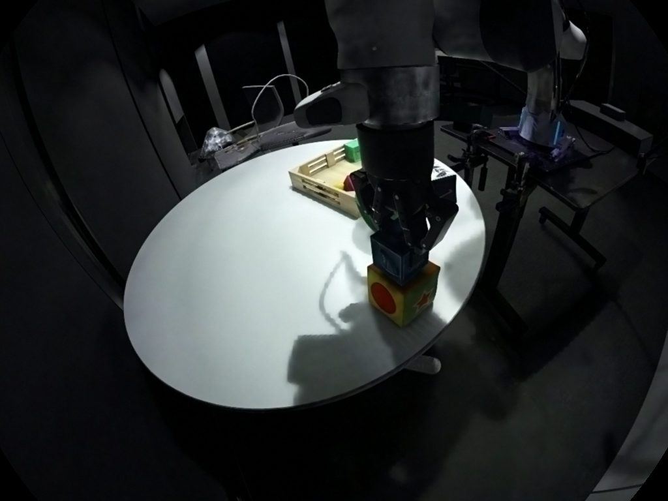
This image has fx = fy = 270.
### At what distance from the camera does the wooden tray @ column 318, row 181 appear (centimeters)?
66.0

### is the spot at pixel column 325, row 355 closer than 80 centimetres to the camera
yes

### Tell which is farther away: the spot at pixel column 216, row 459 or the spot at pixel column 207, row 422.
spot at pixel column 207, row 422

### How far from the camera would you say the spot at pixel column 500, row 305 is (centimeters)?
101.6

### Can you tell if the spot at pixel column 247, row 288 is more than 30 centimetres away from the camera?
yes

